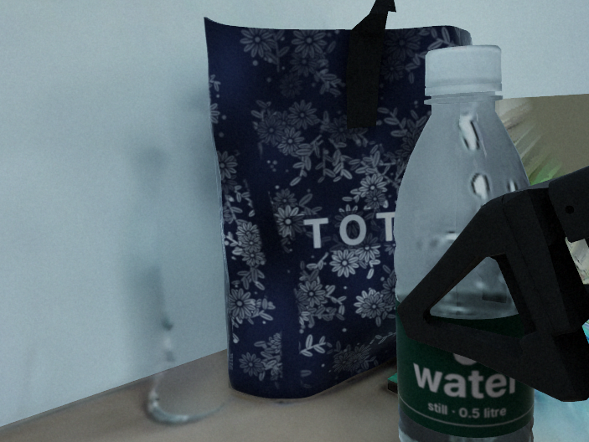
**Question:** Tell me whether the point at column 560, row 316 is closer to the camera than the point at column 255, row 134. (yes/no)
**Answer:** yes

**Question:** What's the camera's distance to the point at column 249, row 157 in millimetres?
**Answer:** 385 mm

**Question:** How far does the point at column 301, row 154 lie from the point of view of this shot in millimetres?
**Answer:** 384 mm

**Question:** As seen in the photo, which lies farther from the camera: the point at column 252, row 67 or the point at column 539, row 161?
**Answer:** the point at column 539, row 161

